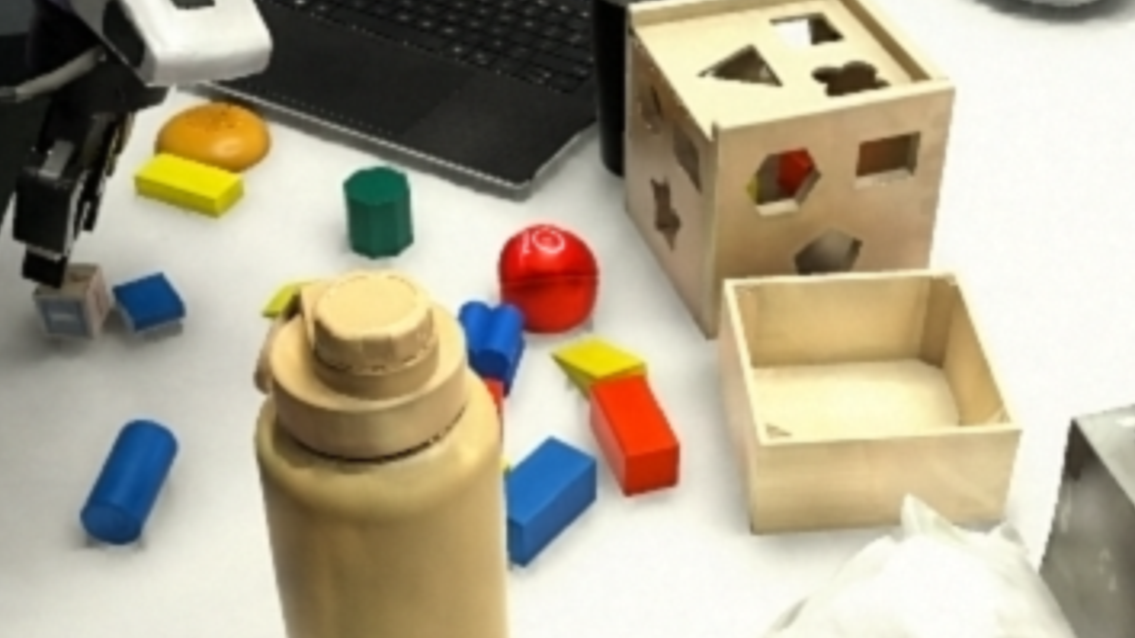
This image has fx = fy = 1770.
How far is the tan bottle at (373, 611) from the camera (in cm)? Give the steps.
Actual size ≈ 8.7 cm
Edges: (285, 621), (509, 596)
Apparent size = √((509 - 285)² + (621 - 596)²) = 225 px
Depth = focal length · actual size / apparent size = 1770 · 8.7 / 225 = 68.4 cm
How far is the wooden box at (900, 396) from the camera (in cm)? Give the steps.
Actual size ≈ 14.8 cm
Edges: (724, 408), (1006, 390)
Apparent size = √((1006 - 724)² + (408 - 390)²) = 283 px
Depth = focal length · actual size / apparent size = 1770 · 14.8 / 283 = 92.6 cm
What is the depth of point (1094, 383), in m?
0.99
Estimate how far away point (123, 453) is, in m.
0.88
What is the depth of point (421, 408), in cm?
61.2
